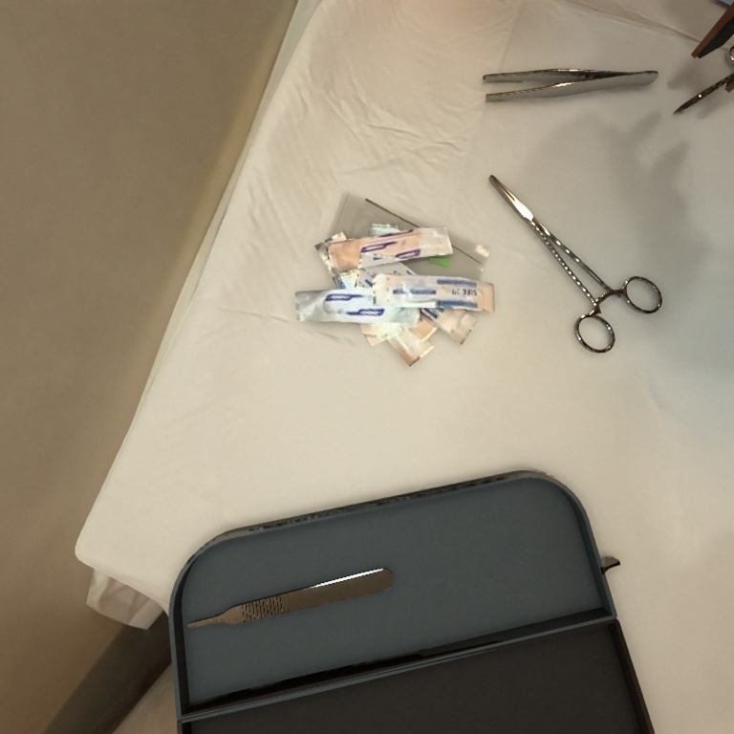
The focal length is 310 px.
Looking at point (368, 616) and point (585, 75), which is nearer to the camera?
point (368, 616)

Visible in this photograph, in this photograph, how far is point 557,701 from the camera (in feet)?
0.603

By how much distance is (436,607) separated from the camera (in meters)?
0.193

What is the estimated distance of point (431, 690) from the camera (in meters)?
0.185

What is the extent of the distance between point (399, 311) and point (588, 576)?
0.214 meters

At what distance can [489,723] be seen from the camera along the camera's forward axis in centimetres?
18.2

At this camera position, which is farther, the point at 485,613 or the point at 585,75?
the point at 585,75

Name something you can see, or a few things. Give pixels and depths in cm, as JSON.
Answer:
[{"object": "long flat packet", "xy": [314, 302], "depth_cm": 22.5}, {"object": "steel tweezers", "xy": [569, 83], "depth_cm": 25.5}]

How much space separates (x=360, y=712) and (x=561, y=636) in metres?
0.131

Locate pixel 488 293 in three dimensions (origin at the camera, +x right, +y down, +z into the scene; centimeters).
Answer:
(9.2, -5.5, 23.0)

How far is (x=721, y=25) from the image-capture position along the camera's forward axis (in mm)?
213

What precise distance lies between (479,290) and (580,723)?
0.277 m

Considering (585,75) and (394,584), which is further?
(585,75)

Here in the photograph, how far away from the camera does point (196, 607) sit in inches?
7.58

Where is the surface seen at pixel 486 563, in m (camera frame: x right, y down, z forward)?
(0.078, 0.127, 0.198)

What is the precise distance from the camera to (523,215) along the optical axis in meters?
0.241

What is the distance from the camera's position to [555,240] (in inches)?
9.36

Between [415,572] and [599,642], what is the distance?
0.121m
